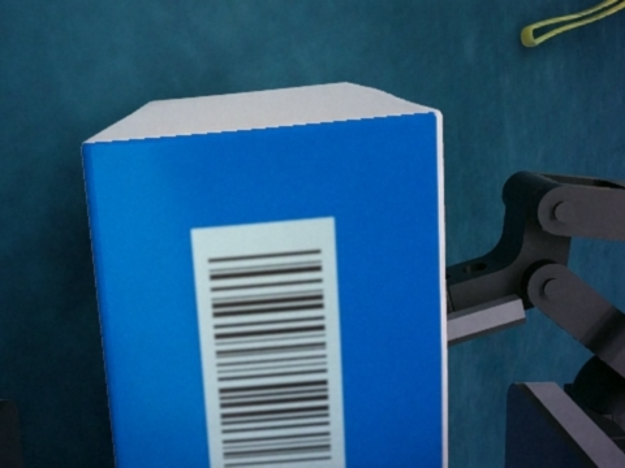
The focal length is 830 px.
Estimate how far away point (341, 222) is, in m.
0.122
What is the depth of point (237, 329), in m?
0.126
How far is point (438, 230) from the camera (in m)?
0.123
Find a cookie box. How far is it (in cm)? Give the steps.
Position in the image: (259, 289)
Opposite edges: (95, 280), (445, 273)
Span in the image = sqrt((445 - 95)**2 + (280 - 273)**2) = 350 px
Physical span ~ 5.2 cm
Depth = focal length * physical span / span in the image = 830 * 5.2 / 350 = 12.3 cm
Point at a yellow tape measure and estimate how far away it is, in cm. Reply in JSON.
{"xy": [527, 33], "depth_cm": 36.7}
